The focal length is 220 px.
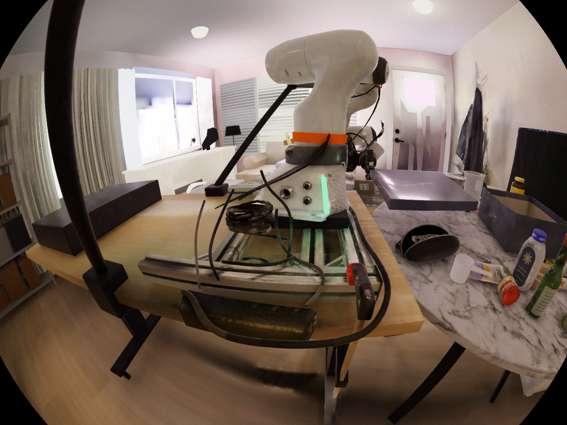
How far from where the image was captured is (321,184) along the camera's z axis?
41.3cm

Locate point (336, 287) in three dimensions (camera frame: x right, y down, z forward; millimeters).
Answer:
(71, 101, 278)

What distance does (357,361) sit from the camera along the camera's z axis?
87.1 cm

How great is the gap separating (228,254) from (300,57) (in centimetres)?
39.2

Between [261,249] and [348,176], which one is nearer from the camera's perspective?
[261,249]

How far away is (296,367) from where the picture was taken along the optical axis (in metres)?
0.88

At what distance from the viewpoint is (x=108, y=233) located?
0.54 meters

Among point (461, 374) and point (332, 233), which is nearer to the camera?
point (332, 233)

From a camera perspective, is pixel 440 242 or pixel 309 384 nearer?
pixel 440 242

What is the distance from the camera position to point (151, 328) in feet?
3.17

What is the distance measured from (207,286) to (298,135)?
32.2 cm

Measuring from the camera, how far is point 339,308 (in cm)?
28.0

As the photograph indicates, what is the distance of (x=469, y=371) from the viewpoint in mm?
613

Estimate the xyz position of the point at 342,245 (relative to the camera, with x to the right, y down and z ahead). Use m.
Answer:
(0.113, 0.064, 0.408)

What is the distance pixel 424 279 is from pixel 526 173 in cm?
160.0

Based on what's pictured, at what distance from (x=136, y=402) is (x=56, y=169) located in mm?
1166

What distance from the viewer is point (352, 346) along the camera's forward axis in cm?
23.3

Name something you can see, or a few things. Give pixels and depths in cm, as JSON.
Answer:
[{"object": "white bottle", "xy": [525, 266], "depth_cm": 25.4}, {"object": "flat black box", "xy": [139, 197], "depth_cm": 69.8}]
